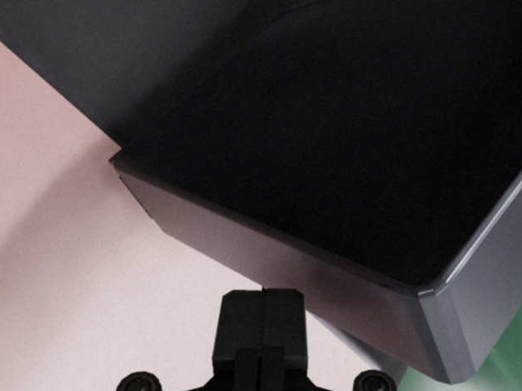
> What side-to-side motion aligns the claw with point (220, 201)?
left: 0.010 m
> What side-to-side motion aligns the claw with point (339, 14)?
right: 0.020 m
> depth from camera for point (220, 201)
0.122 m
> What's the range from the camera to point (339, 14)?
0.166 m
